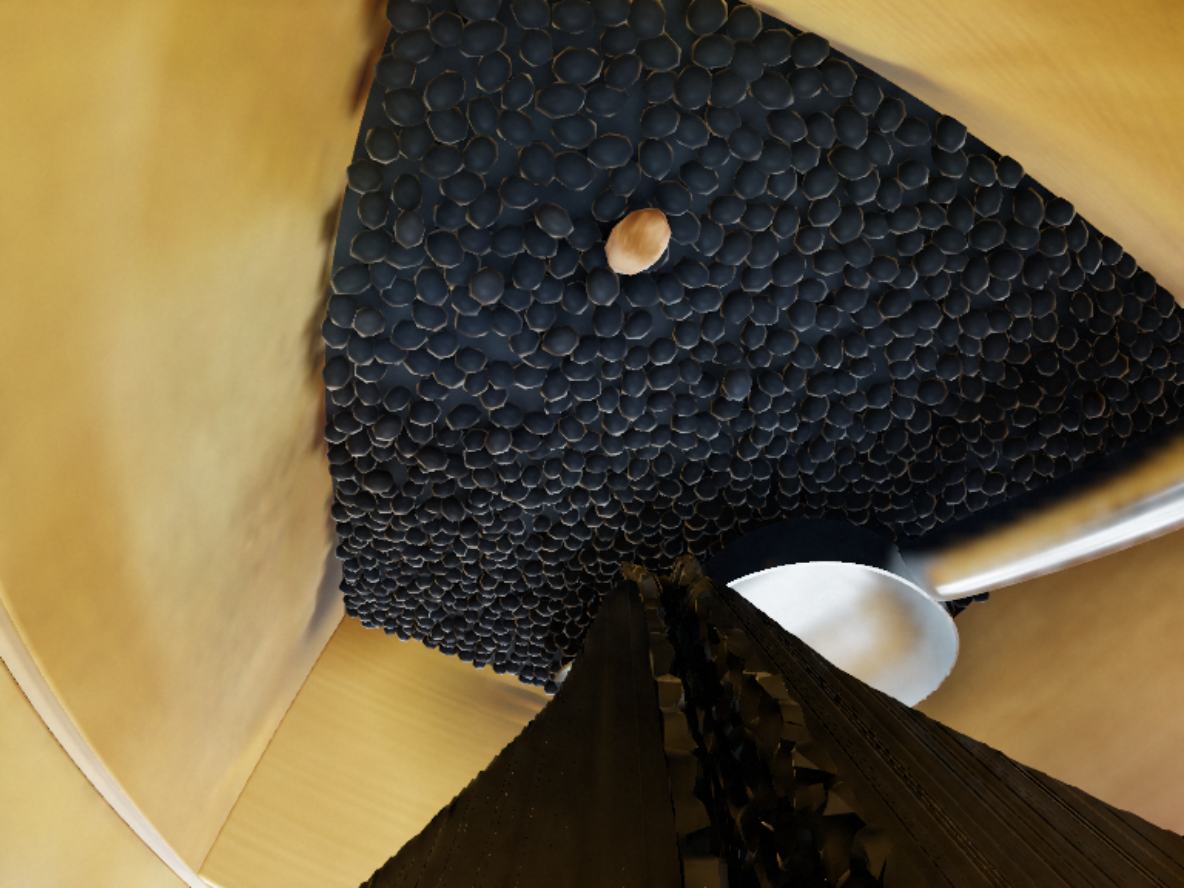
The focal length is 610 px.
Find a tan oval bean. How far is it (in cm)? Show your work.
Location: (645, 227)
Edges: (620, 222), (656, 261)
Size in the image = √((656 − 620)² + (261 − 222)²) = 53 px
Actual size ≈ 1.1 cm
Depth = focal length × actual size / size in the image = 610 × 1.1 / 53 = 12.7 cm
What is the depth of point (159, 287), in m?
0.071
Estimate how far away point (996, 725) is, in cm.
15.7
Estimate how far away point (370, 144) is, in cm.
10.5
